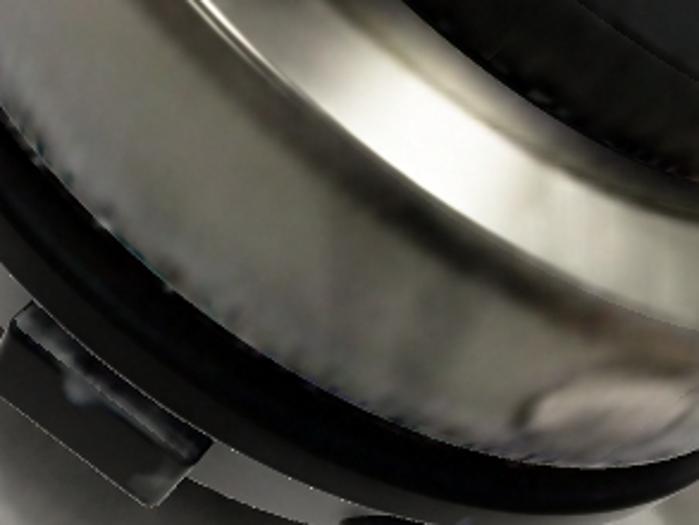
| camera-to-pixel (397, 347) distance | 3.2 inches |
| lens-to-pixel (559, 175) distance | 3.1 inches |
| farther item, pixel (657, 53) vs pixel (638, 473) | pixel (638, 473) |
